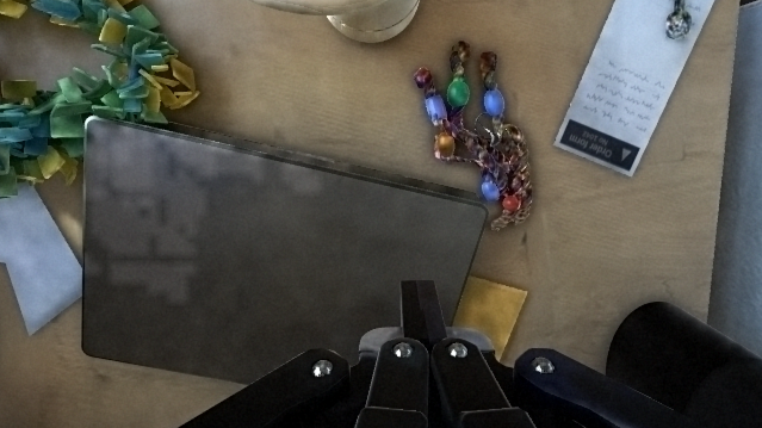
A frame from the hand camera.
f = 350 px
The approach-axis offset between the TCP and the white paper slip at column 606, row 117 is 234mm.
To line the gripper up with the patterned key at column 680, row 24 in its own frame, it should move 269mm to the right and 160mm up.
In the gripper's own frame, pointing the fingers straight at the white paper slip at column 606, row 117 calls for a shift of 206mm to the right and 71mm up.
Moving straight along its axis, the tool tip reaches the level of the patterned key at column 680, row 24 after 234mm.
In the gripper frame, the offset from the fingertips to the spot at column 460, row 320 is 63mm to the right, 143mm down and 223mm forward.
